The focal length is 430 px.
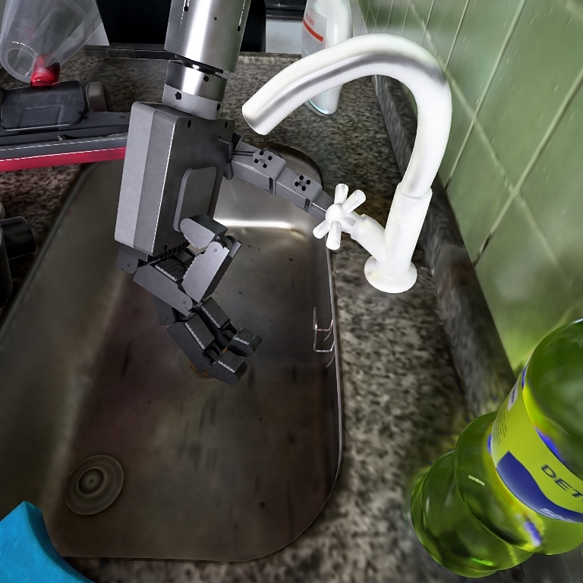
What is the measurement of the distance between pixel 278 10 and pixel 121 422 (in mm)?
1137

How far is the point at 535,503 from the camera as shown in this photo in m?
0.165

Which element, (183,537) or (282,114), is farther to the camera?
(183,537)

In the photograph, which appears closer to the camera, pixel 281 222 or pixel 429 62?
pixel 429 62

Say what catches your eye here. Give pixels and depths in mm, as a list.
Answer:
- tap handle (338,216): 356 mm
- sink strainer (80,498): 403 mm
- white tap (385,270): 386 mm
- tap spout (420,174): 311 mm

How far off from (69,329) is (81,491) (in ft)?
0.542

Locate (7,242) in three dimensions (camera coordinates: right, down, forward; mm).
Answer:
(-246, -42, 371)

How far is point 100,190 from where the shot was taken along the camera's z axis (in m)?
0.540

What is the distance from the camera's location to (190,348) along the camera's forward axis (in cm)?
38.1

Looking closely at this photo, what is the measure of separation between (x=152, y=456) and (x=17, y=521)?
0.654 feet

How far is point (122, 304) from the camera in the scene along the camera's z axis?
55.5 cm

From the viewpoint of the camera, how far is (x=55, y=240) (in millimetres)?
443

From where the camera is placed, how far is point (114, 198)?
0.569 meters

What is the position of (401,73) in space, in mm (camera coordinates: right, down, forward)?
(66, -130, 256)

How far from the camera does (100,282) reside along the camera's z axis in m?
0.538

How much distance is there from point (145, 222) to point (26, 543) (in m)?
0.206

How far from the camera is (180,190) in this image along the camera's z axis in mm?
316

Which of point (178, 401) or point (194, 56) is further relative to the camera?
point (178, 401)
